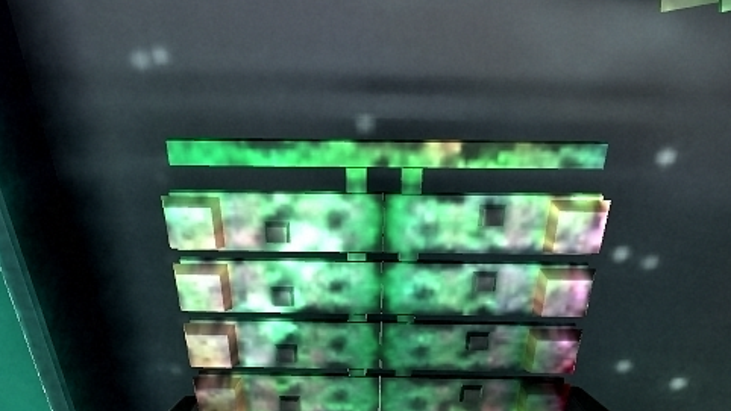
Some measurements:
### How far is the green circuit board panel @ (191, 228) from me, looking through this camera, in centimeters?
Approximately 8.6 cm.

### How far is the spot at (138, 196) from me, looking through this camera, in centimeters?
Approximately 12.8 cm.

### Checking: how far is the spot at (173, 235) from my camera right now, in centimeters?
Approximately 8.7 cm.

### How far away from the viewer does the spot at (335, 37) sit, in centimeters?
Approximately 11.1 cm.

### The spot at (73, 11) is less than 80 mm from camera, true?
Nope.

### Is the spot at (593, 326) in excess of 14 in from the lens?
Nope.

